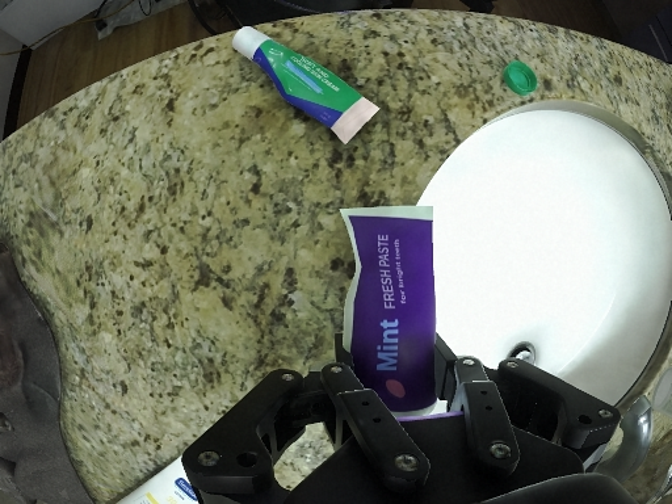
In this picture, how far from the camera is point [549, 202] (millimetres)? Approximately 343 mm.
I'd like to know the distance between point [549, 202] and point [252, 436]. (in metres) Approximately 0.421 m.
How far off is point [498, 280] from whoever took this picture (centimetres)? Approximately 36.6 cm.
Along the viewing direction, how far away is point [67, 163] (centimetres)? Approximately 20.0 cm.
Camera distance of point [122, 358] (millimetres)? Approximately 205 mm.
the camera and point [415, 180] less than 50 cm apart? Yep.
